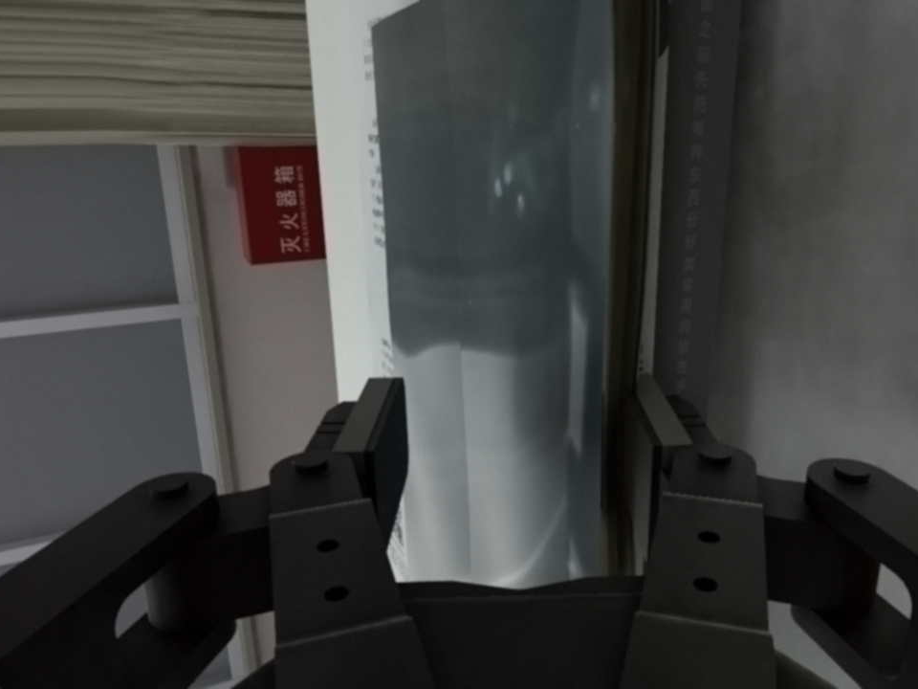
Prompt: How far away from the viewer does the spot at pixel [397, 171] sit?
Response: ~23.1 cm.

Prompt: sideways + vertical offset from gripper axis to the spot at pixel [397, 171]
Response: Left: 3.3 cm; up: 4.3 cm.

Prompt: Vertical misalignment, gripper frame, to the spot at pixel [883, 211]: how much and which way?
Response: Up: 4.2 cm.

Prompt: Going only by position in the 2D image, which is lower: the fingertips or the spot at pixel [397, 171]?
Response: The fingertips.

